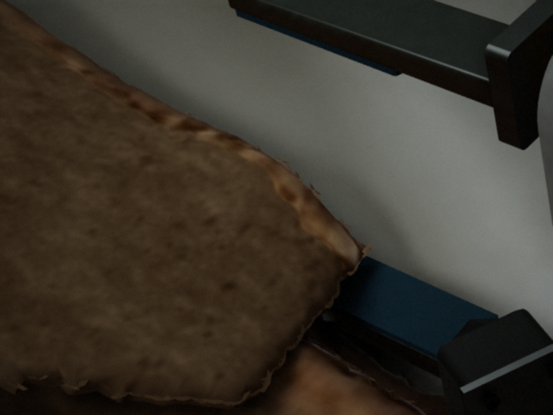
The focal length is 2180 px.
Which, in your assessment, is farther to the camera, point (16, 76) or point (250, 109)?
point (250, 109)

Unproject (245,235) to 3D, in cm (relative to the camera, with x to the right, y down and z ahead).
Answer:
(-0.8, 0.7, 57.7)

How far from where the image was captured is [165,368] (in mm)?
533

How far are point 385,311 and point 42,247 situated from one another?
9.7 centimetres

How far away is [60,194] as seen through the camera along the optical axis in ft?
1.866

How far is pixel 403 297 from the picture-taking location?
1.934 feet

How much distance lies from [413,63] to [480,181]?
0.138 meters

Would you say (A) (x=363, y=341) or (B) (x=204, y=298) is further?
(A) (x=363, y=341)

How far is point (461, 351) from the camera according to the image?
1.598 feet

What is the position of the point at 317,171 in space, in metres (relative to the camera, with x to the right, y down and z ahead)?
(0.012, -0.010, 0.633)

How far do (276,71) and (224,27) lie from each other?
0.023 metres

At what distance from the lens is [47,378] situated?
0.522 metres

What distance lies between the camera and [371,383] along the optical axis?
1.835 ft

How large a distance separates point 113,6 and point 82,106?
0.074 meters

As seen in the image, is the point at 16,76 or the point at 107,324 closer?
the point at 107,324

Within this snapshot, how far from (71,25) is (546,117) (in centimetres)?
24.2

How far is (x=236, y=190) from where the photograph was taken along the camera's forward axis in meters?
0.588

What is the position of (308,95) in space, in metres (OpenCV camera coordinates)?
(0.010, -0.033, 0.649)

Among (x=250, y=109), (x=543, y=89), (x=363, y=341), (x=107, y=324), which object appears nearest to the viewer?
(x=543, y=89)

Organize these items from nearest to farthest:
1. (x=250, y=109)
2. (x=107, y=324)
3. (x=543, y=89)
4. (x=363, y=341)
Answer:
(x=543, y=89) < (x=107, y=324) < (x=363, y=341) < (x=250, y=109)

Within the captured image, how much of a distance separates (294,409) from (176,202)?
68 mm

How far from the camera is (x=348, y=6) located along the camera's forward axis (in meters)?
0.517

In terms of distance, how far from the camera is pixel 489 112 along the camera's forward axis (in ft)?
2.117
